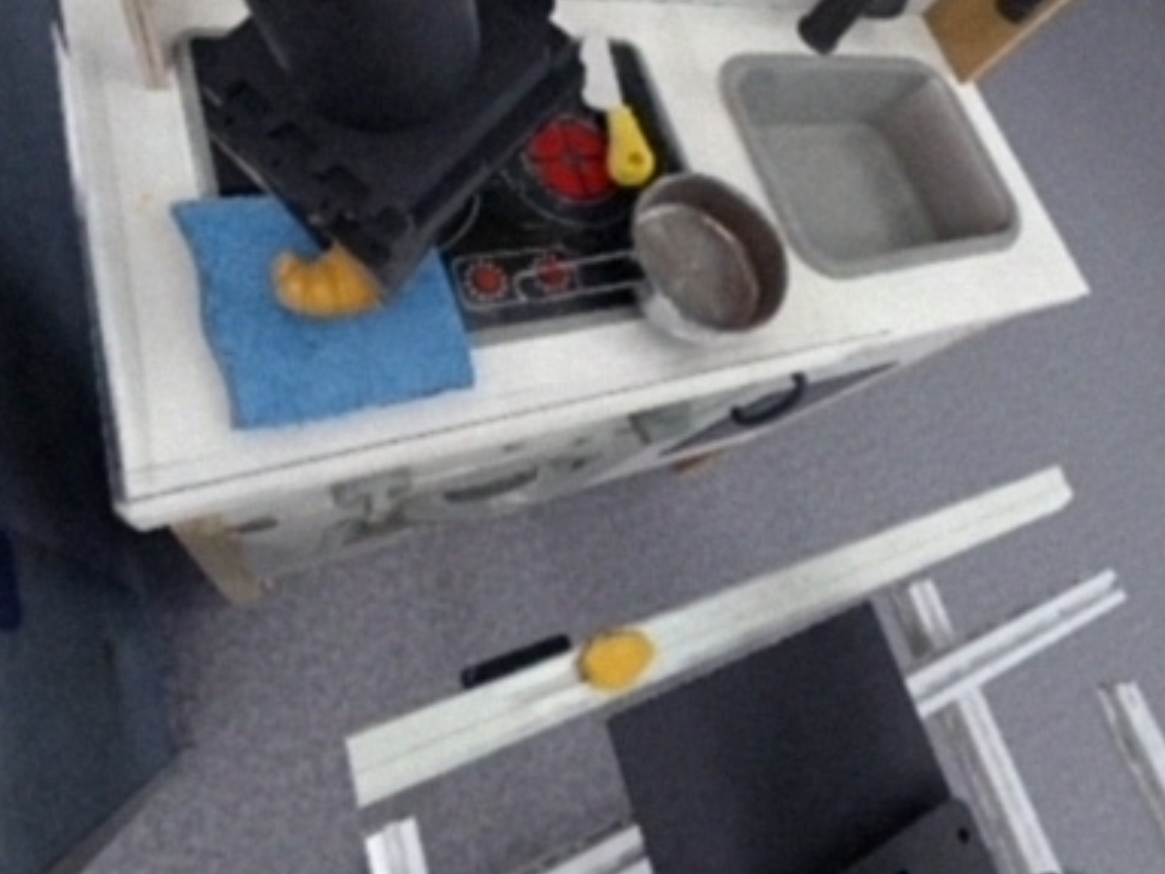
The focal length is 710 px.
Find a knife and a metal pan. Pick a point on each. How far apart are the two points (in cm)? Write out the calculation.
Knife: pixel (632, 144), depth ≈ 41.2 cm
Metal pan: pixel (687, 241), depth ≈ 42.0 cm
Offset in the image plane ≈ 6.4 cm
Depth offset = 42.0 − 41.2 = 0.8 cm
Total distance = √(offset in the image plane² + depth offset²) = √(6.4² + 0.8²) = 6.4 cm
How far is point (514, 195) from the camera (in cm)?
39.0
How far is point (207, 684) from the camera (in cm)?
79.4
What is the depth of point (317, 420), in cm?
30.5
